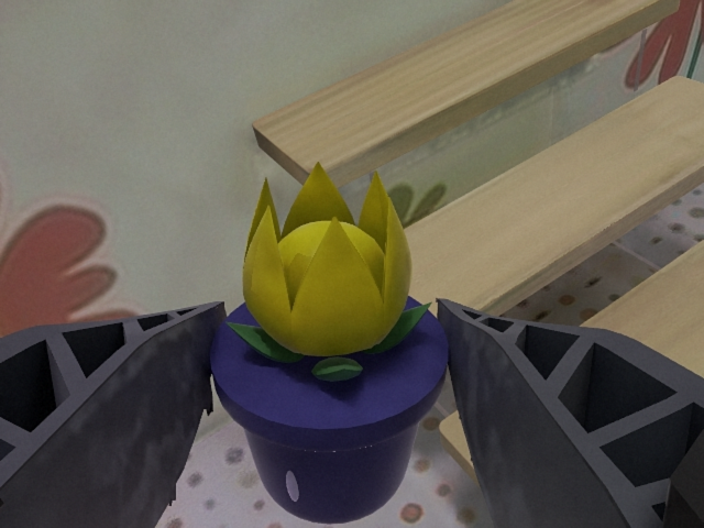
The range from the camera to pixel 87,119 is 214 millimeters.
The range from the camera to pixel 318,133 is 243 millimeters.
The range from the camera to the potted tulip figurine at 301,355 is 100 millimeters.
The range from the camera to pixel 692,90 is 294 millimeters.
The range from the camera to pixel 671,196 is 253 millimeters.
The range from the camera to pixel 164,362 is 80 millimeters.
